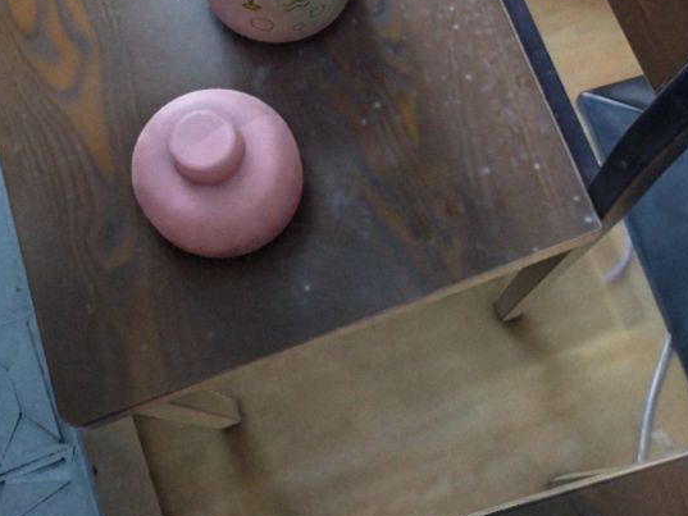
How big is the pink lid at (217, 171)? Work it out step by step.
Real span ≈ 10.7 cm
Endpoints: (157, 112), (279, 233)
Span in the image = √((279 - 157)² + (233 - 112)²) = 172 px
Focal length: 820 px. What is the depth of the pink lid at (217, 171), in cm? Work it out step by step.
Distance from the camera = focal length × real span / span in the image = 820 × 10.7 / 172 = 51.0 cm
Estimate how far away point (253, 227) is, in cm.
51.3
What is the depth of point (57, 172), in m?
0.558
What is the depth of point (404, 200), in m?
0.562
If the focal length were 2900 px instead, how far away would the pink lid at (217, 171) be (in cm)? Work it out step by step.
Distance from the camera = focal length × real span / span in the image = 2900 × 10.7 / 172 = 180.4 cm
